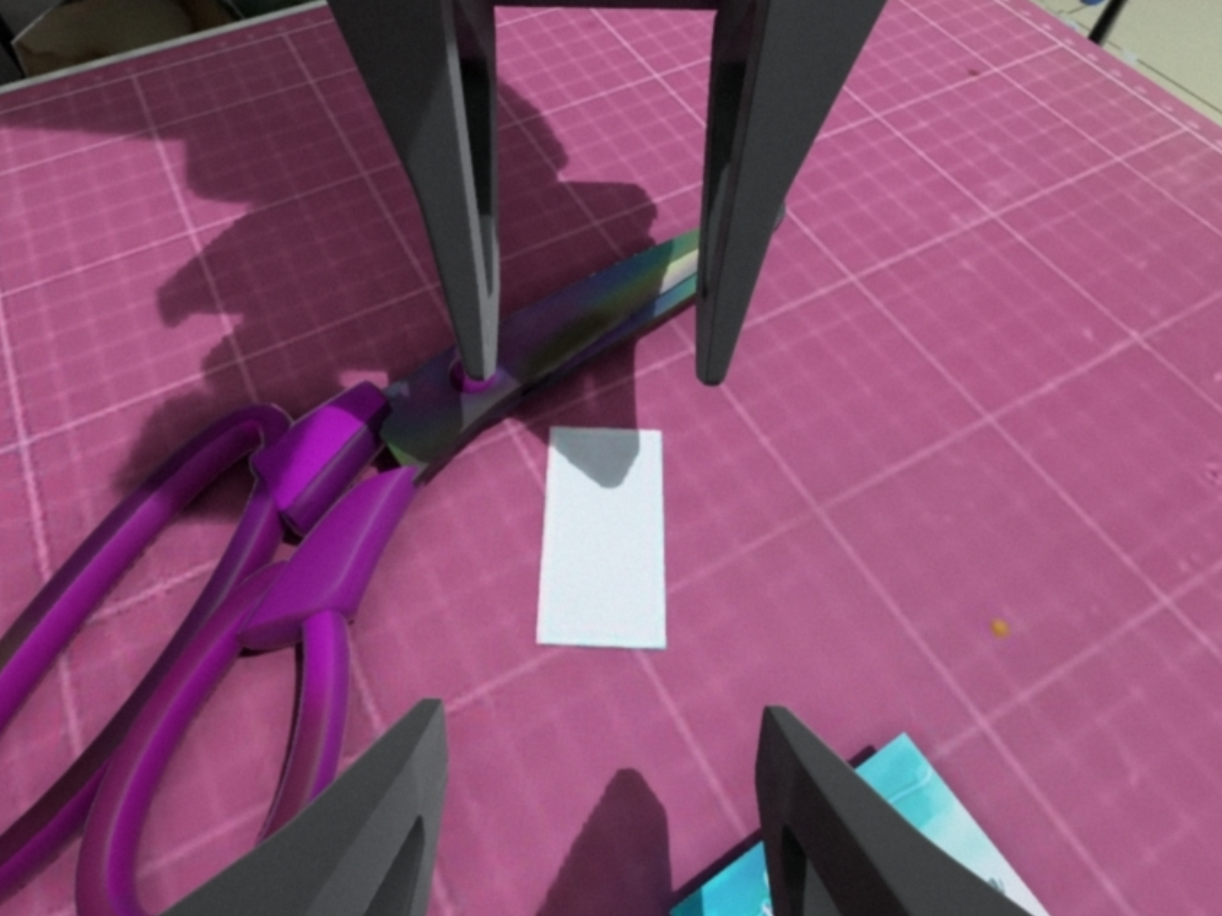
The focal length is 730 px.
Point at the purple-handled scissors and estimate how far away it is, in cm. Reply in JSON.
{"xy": [442, 419], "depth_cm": 16.0}
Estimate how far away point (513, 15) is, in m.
0.26
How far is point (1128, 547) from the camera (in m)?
0.15
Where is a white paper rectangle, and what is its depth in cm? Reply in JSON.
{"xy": [582, 597], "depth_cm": 14.8}
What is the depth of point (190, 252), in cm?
19.8
